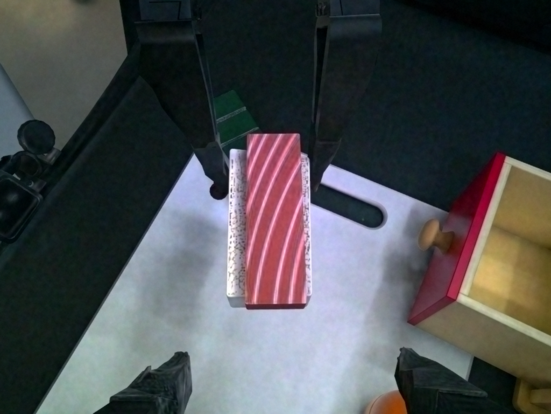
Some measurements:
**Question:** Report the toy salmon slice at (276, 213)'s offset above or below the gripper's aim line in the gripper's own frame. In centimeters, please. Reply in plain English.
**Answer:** Viewed through the wrist-mounted camera, the toy salmon slice at (276, 213) is displaced vertically from the gripper's boresight by 2.5 centimeters up.

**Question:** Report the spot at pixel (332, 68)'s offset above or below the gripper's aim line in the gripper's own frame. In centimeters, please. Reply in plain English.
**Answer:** Viewed through the wrist-mounted camera, the spot at pixel (332, 68) is displaced vertically from the gripper's boresight by 8.0 centimeters up.

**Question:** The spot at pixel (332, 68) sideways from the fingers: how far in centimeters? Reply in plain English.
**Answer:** The off-center distance of the spot at pixel (332, 68) from the gripper centerline is 1.7 centimeters to the right.

